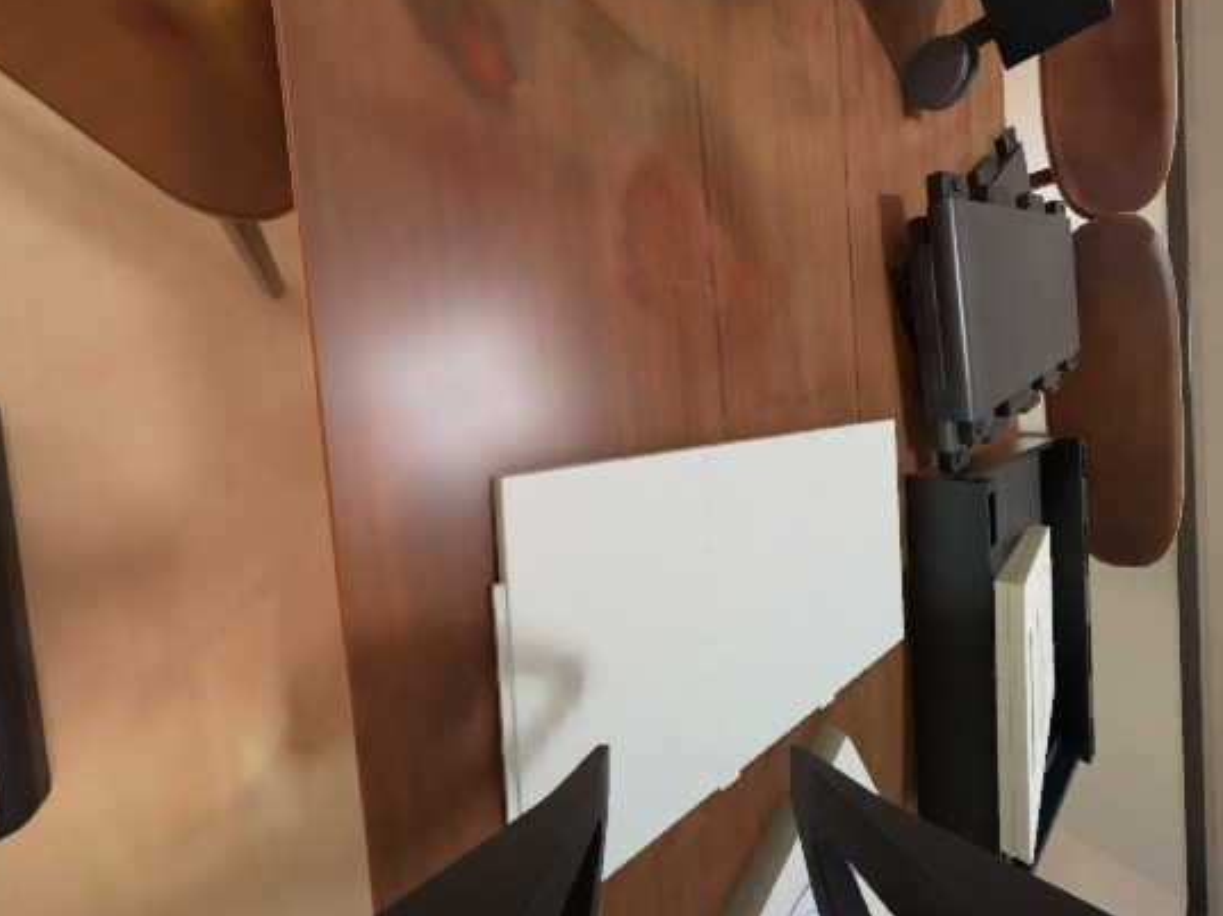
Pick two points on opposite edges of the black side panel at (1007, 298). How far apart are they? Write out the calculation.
True span ≈ 19.7 cm
Endpoints: (995, 182), (1019, 410)
Span in pixels = sqrt((1019 - 995)^2 + (410 - 182)^2) = 229 px
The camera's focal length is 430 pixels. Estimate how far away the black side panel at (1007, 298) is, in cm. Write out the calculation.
Distance from the camera = focal length * true span / span in pixels = 430 * 19.7 / 229 = 37.0 cm
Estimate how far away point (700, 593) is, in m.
0.202
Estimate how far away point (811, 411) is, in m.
0.275
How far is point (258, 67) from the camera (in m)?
0.338
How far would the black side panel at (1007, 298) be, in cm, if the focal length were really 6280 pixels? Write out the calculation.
Distance from the camera = focal length * true span / span in pixels = 6280 * 19.7 / 229 = 540.2 cm
